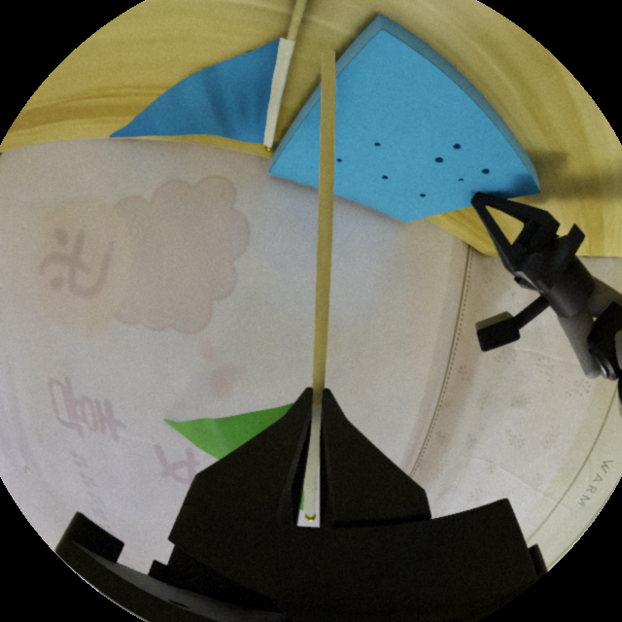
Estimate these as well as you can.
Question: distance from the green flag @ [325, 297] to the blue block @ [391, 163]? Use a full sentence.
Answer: The distance separating the green flag @ [325, 297] and the blue block @ [391, 163] is roughly 167 mm.

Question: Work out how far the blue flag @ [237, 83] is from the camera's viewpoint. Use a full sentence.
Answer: In this image, the depth of the blue flag @ [237, 83] is roughly 119 mm.

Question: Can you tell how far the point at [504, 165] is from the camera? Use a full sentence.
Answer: The point at [504, 165] is at a depth of 125 mm.

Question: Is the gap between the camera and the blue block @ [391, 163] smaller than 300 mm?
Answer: Yes

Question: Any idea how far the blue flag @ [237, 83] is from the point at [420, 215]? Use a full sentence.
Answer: Taking depth into account, the blue flag @ [237, 83] and the point at [420, 215] are 253 mm apart.

